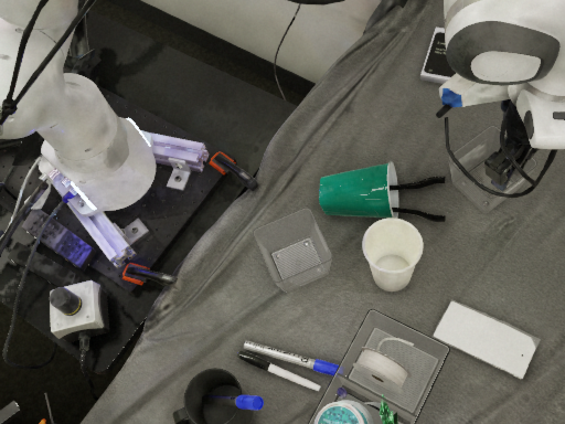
Q1. Determine whether the white cup at [392, 246] is located at a distance greater than 1400 mm from the camera.
A1. No

Q2. distance camera the empty clear square tray at [273, 237]
A2. 1057 mm

Q3. Which one is more distant from the lens: the green cup at [377, 197] or point [398, 98]?
A3. Point [398, 98]

Q4. So how far is the empty clear square tray at [273, 237] from the stop button box at [86, 321]?
A4. 325 mm

Q5. What's the camera depth reading for the stop button box at [86, 321]?
A5. 1017 mm

Q6. Please tell me the depth of point [248, 167] as seen from the camera.
A6. 1179 mm

Q7. What's the 3D distance point [174, 294] to point [50, 139]?
A7. 317 mm

Q8. From the camera's point of view, which is nearer: point [50, 139] or point [83, 24]?
A8. Point [50, 139]

